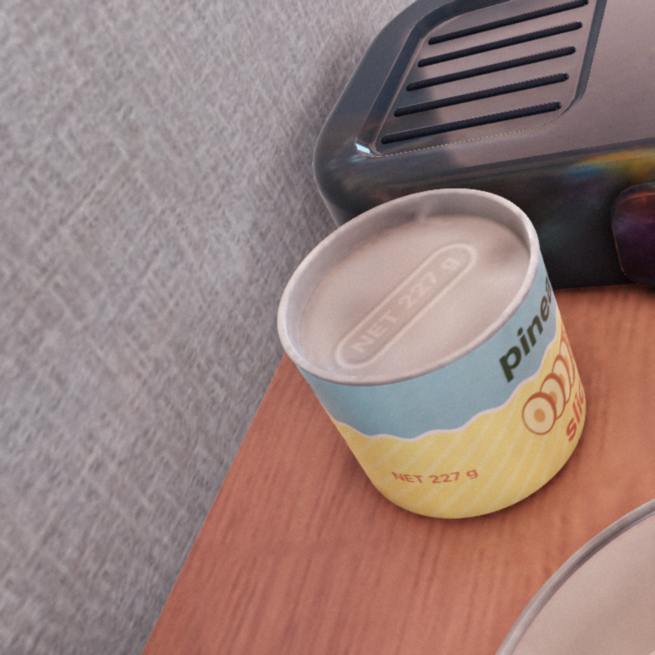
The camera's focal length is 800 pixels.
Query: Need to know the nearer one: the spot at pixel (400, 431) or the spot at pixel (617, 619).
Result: It looks like the spot at pixel (617, 619) is nearer.
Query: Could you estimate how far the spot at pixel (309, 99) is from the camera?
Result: That's 31.6 cm.
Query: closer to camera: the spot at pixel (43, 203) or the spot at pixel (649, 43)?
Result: Closer: the spot at pixel (43, 203)
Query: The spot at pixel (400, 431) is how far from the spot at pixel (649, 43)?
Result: 14.6 cm
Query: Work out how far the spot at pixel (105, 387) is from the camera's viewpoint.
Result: I'd say 21.9 cm.
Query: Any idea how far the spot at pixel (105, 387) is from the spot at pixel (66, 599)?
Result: Close to 5.6 cm.
